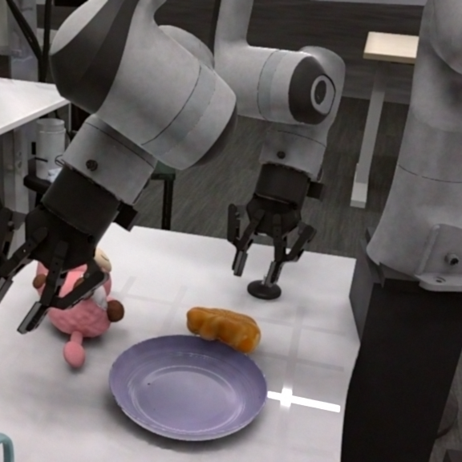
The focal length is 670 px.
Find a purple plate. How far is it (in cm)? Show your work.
Pixel: (186, 400)
Endpoints: (110, 387), (267, 387)
Size in pixels = 267 − 110 = 157 px
True size ≈ 19.5 cm
Depth = focal length × true size / size in pixels = 670 × 19.5 / 157 = 83.2 cm
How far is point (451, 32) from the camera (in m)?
0.756
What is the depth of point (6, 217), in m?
0.708
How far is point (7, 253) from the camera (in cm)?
72.5
